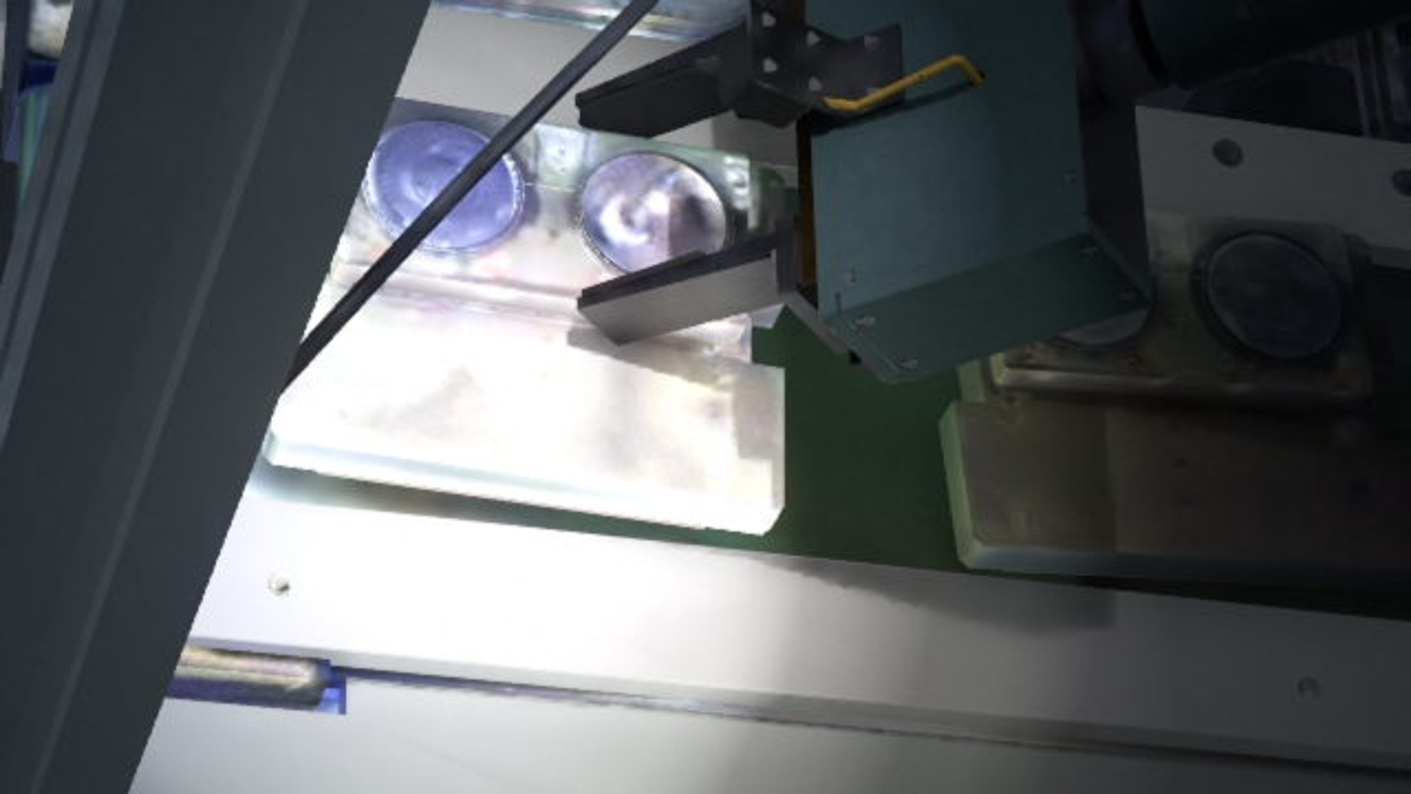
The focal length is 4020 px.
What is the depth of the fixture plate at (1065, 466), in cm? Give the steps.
Real size ~ 13.5 cm
Edges: (961, 385), (1373, 405)
Size in the image = sqrt((1373 - 961)**2 + (405 - 385)**2) = 412 px
Depth = focal length * real size / size in the image = 4020 * 13.5 / 412 = 131.7 cm
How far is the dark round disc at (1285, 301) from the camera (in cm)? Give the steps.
Real size ~ 4.5 cm
Edges: (1210, 264), (1338, 328)
Size in the image = sqrt((1338 - 1210)**2 + (328 - 264)**2) = 143 px
Depth = focal length * real size / size in the image = 4020 * 4.5 / 143 = 126.5 cm
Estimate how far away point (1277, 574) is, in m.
1.24
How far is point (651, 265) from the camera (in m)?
1.20
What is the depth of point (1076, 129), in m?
1.10
